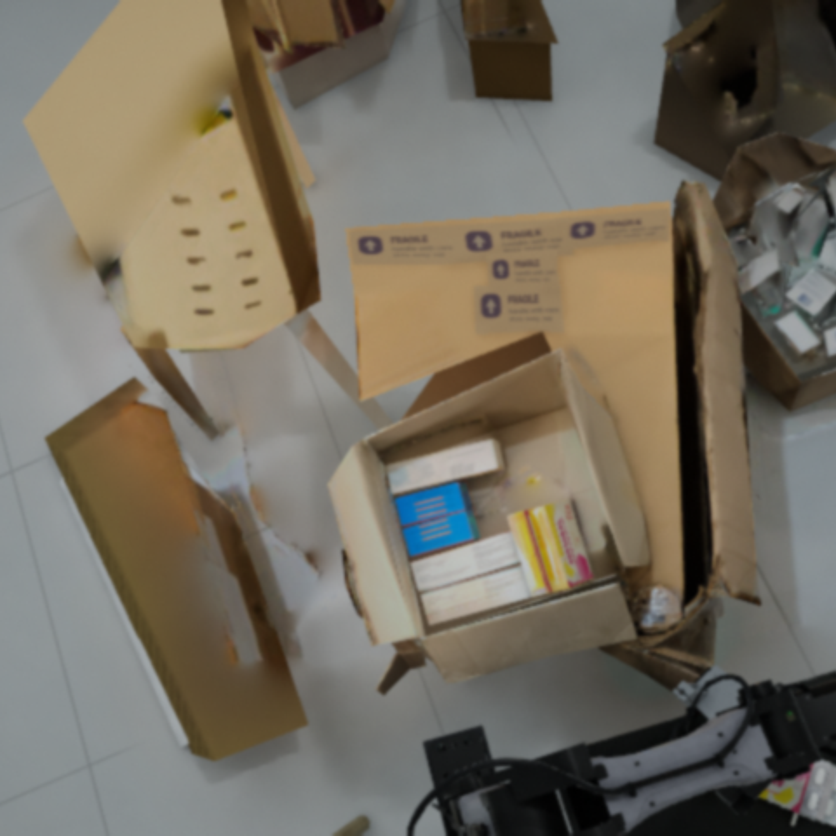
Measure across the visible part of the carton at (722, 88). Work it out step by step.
Physical span ≈ 21.3 cm
Edge pixels: (661, 83), (783, 94)
Apparent span = √((783 - 661)² + (94 - 83)²) = 122 px
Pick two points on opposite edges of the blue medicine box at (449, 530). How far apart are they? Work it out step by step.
Physical span ≈ 9.2 cm
Edge pixels: (405, 543), (475, 523)
Apparent span = √((475 - 405)² + (543 - 523)²) = 73 px
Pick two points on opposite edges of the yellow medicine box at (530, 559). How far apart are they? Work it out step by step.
Physical span ≈ 10.5 cm
Edge pixels: (518, 512), (540, 595)
Apparent span = √((540 - 518)² + (595 - 512)²) = 86 px
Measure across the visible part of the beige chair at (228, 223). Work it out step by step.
Physical span ≈ 35.0 cm
Edge pixels: (97, 274), (304, 194)
Apparent span = √((304 - 97)² + (274 - 194)²) = 222 px
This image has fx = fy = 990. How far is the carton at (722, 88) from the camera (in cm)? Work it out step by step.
Distance = focal length × physical span / apparent span = 990 × 21.3 / 122 = 172.8 cm
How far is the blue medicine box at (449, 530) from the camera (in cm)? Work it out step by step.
Distance = focal length × physical span / apparent span = 990 × 9.2 / 73 = 124.8 cm
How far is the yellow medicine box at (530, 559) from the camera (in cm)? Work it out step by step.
Distance = focal length × physical span / apparent span = 990 × 10.5 / 86 = 120.9 cm
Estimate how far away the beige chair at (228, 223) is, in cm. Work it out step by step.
Distance = focal length × physical span / apparent span = 990 × 35.0 / 222 = 156.1 cm
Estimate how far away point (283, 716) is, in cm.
163.8
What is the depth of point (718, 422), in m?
1.294
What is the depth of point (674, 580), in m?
1.232
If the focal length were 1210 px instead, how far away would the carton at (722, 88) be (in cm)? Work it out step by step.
Distance = focal length × physical span / apparent span = 1210 × 21.3 / 122 = 211.3 cm
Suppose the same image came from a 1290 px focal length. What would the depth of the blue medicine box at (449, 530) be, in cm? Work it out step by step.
Distance = focal length × physical span / apparent span = 1290 × 9.2 / 73 = 162.6 cm
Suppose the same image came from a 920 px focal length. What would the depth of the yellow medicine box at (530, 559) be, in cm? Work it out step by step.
Distance = focal length × physical span / apparent span = 920 × 10.5 / 86 = 112.3 cm
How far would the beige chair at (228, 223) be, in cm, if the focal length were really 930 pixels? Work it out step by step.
Distance = focal length × physical span / apparent span = 930 × 35.0 / 222 = 146.6 cm
